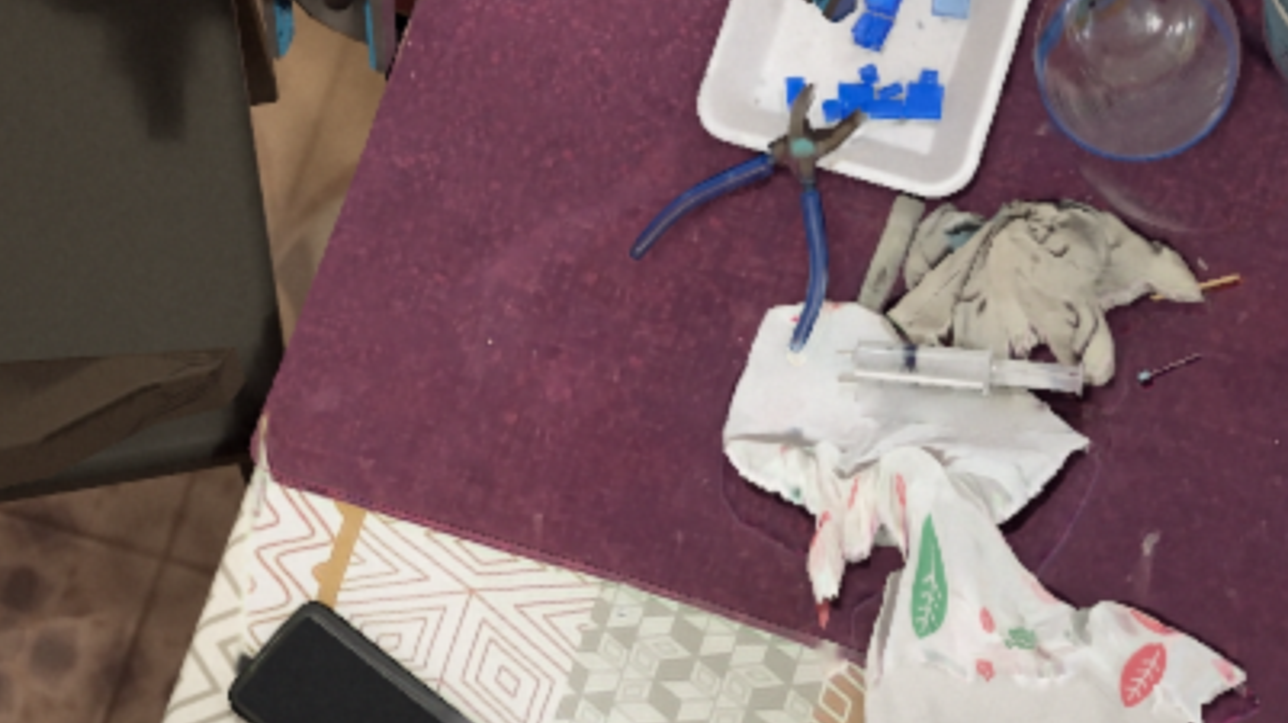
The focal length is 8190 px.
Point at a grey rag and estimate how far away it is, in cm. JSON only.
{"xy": [1074, 271], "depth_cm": 448.8}
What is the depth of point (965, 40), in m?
4.558
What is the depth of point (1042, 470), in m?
4.460
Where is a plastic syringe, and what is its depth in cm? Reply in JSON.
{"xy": [987, 371], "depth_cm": 447.2}
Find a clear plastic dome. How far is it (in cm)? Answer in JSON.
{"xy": [1116, 56], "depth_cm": 446.8}
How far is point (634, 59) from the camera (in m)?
4.579
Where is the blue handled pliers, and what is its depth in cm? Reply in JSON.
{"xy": [801, 152], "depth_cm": 451.9}
